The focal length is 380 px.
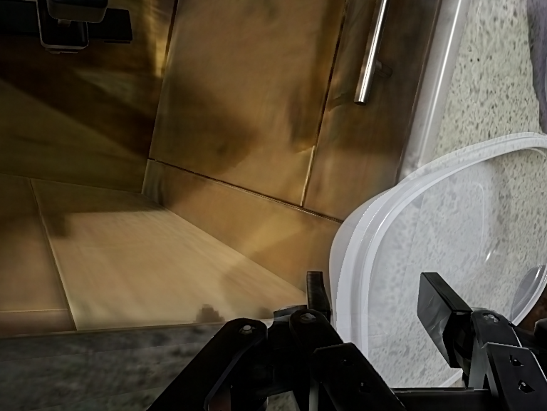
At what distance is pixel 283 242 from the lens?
0.433 m

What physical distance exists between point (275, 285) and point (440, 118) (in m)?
0.231

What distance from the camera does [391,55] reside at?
1.101 ft

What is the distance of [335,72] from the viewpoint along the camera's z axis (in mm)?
396

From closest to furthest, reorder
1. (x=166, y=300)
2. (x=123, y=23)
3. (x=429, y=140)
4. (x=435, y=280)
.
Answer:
1. (x=435, y=280)
2. (x=429, y=140)
3. (x=166, y=300)
4. (x=123, y=23)

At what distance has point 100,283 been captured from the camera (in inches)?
12.36

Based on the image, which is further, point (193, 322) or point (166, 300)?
point (166, 300)

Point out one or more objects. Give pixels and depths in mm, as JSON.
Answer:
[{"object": "cabinet door", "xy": [259, 51], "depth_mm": 535}]

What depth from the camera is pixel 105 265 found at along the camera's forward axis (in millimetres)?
358

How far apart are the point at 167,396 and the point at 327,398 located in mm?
38

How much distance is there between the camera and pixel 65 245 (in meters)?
0.395

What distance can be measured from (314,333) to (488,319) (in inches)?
2.26

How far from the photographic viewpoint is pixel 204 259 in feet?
1.459

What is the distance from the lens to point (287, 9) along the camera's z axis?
489mm

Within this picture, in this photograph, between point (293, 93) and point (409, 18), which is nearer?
point (409, 18)

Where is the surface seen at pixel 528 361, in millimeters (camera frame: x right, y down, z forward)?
(62, 38, 87)

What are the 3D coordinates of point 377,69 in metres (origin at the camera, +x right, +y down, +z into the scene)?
(0.091, -0.118, 0.323)

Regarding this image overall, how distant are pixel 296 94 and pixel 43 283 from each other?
312mm
